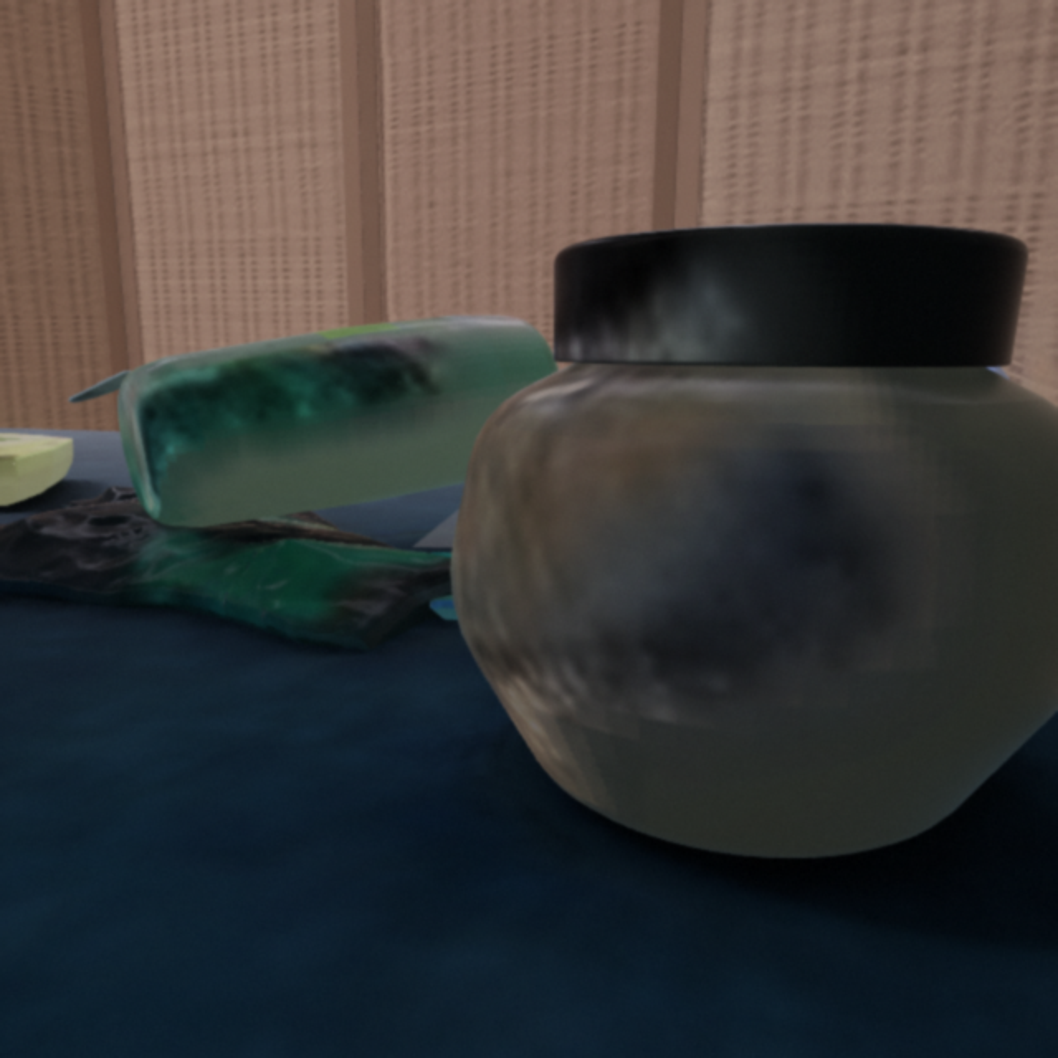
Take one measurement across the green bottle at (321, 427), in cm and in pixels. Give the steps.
Real size ≈ 5.3 cm
Edge pixels: (306, 334), (334, 507)
Size in the image = sqrt((334 - 306)^2 + (507 - 334)^2) = 175 px
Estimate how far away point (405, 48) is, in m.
1.371
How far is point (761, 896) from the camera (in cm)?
12.0
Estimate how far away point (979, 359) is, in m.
0.118
